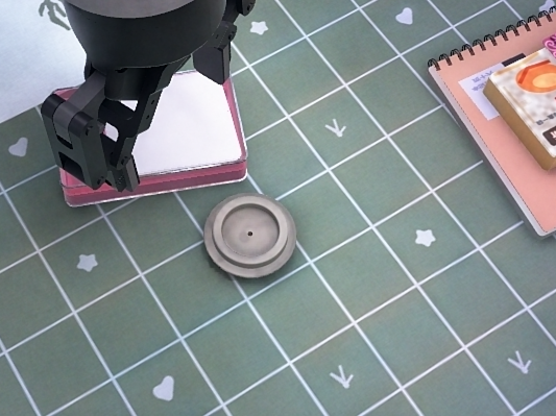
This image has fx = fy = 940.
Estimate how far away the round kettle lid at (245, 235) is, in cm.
60.6
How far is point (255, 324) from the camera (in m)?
0.595
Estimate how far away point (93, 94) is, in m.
0.439
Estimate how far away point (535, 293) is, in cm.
60.6
